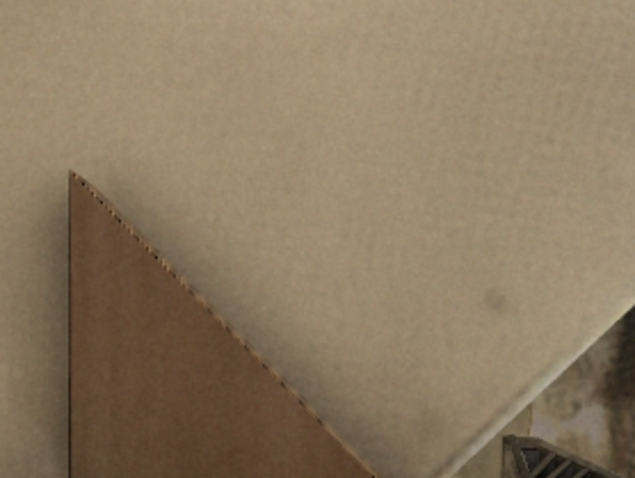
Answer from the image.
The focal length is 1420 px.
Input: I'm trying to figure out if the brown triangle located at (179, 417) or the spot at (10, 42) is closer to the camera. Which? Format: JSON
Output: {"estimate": "brown triangle located at (179, 417)"}
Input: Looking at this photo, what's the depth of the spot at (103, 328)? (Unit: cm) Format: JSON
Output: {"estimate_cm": 18.7}
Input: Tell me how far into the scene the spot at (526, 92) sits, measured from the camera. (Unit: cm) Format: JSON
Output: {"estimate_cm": 21.4}
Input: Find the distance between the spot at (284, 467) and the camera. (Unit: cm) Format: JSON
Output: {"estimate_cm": 18.6}
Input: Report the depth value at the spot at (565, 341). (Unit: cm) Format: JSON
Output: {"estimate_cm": 21.1}
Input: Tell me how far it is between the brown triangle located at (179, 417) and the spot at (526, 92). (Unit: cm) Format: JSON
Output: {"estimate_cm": 7.3}
